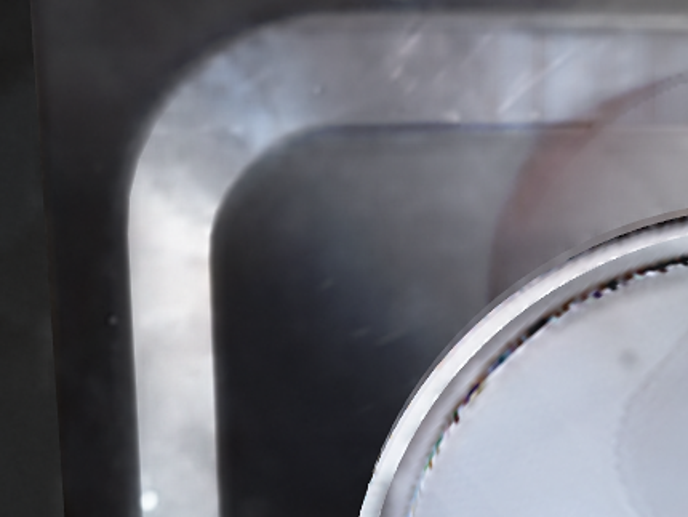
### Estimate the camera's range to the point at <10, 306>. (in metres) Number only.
0.943

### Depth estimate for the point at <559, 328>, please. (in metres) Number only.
0.205

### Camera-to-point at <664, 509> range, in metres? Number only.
0.211

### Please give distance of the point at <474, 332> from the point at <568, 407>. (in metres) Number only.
0.019

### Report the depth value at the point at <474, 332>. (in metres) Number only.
0.202

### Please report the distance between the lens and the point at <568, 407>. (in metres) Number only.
0.207

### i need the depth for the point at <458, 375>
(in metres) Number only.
0.210

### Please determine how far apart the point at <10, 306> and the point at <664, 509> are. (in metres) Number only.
0.780

